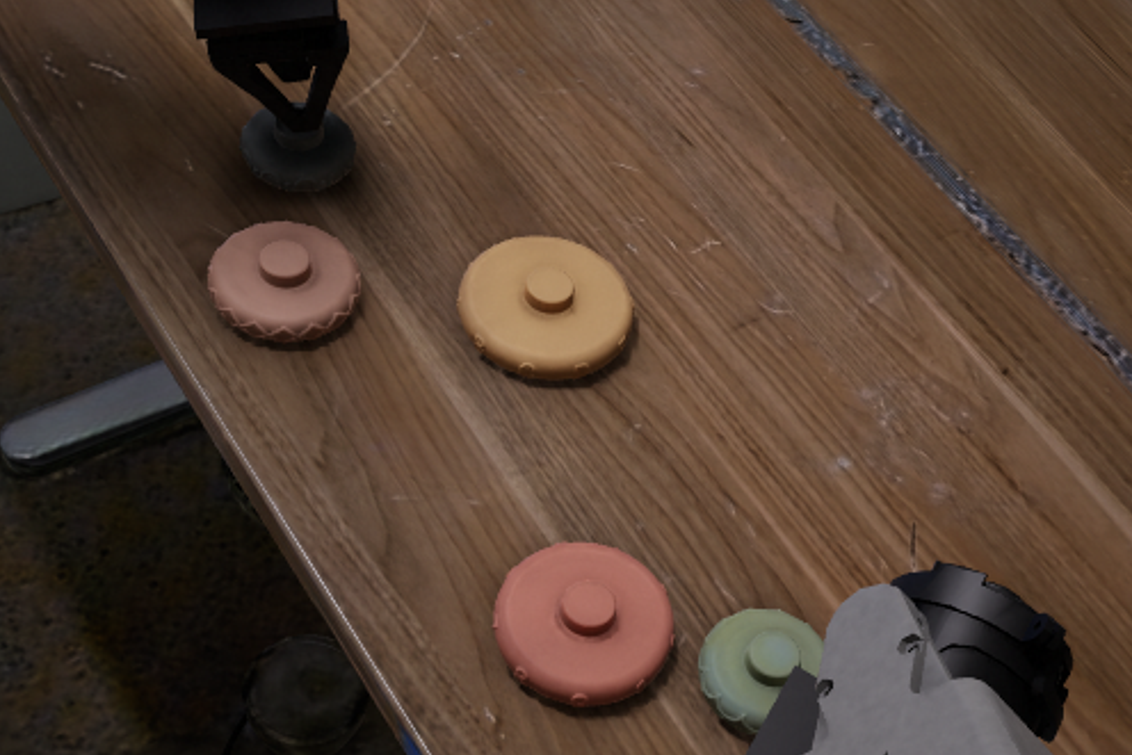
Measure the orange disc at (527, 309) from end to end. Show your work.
Real span ≈ 9.4 cm
Opposite edges: (457, 309), (634, 309)
Apparent span = 634 - 457 = 177 px
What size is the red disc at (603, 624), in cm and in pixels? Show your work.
Real span ≈ 8.4 cm
Opposite edges: (493, 624), (672, 624)
Apparent span = 672 - 493 = 179 px
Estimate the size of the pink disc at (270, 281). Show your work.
Real span ≈ 7.6 cm
Opposite edges: (207, 281), (360, 281)
Apparent span = 360 - 207 = 153 px
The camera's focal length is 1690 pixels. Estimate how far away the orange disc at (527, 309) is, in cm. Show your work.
Depth = focal length · real span / apparent span = 1690 · 9.4 / 177 = 89.8 cm
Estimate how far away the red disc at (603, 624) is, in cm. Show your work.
Depth = focal length · real span / apparent span = 1690 · 8.4 / 179 = 79.3 cm
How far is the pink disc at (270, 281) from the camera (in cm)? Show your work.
Depth = focal length · real span / apparent span = 1690 · 7.6 / 153 = 83.9 cm
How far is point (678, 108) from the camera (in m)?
1.03
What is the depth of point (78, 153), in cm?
90.5
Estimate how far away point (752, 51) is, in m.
1.07
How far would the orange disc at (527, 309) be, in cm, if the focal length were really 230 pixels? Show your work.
Depth = focal length · real span / apparent span = 230 · 9.4 / 177 = 12.2 cm
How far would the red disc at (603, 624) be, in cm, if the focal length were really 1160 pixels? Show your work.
Depth = focal length · real span / apparent span = 1160 · 8.4 / 179 = 54.4 cm
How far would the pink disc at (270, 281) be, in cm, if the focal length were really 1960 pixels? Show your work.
Depth = focal length · real span / apparent span = 1960 · 7.6 / 153 = 97.4 cm
